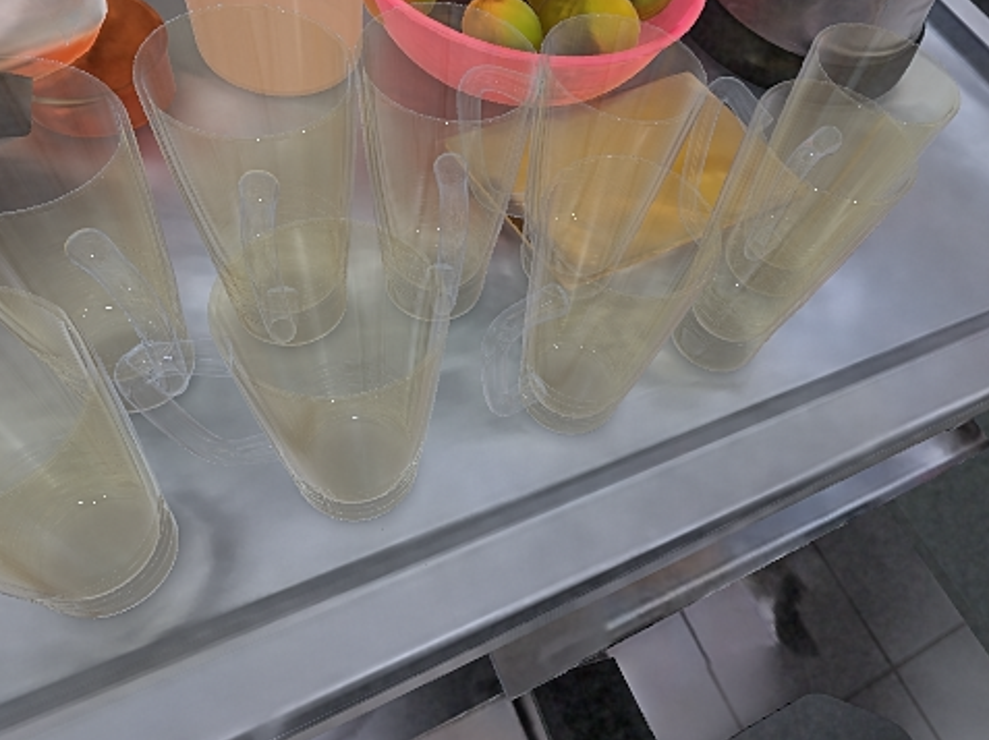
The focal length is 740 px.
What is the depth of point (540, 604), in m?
0.369
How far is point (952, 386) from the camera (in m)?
0.496
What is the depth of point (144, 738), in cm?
30.9
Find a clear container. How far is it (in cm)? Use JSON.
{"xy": [459, 224], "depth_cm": 31.8}
